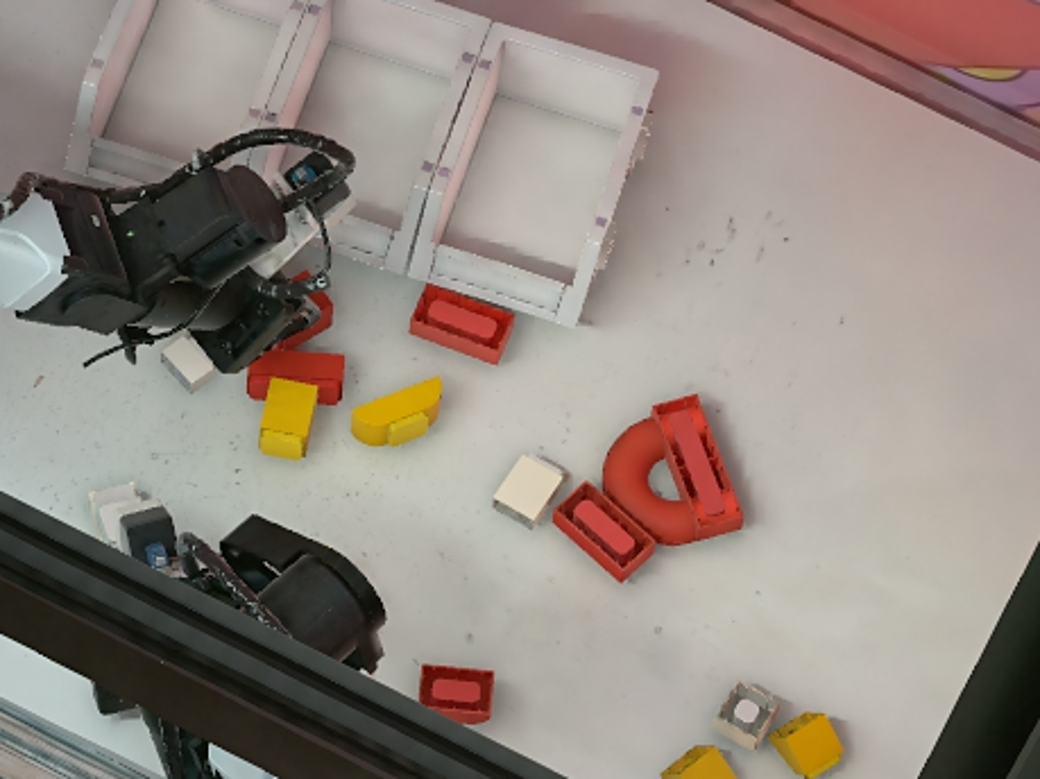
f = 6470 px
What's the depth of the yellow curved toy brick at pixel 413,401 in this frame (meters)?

roughly 4.28 metres

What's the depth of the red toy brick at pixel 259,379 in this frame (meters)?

roughly 4.28 metres

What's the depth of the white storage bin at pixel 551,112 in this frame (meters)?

roughly 4.41 metres

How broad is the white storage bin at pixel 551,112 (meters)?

roughly 0.12 metres

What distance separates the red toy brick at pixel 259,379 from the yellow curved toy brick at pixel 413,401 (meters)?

roughly 0.10 metres

